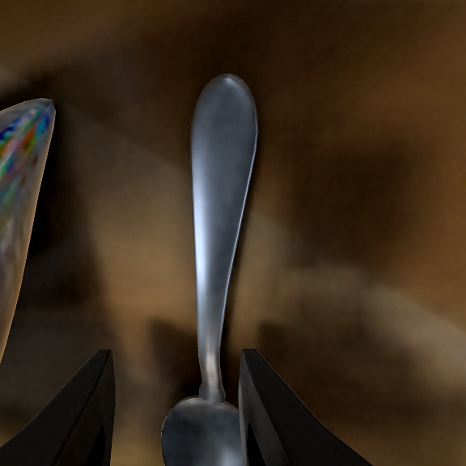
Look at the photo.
<question>Give the distance from the end effector fingertips to the silver metal spoon located at (220, 218). [inches]</question>
<answer>1.3 inches</answer>
<question>Please find the distance between the point at (227, 376) and the gripper's fingertips. [inches]</question>
<answer>1.7 inches</answer>
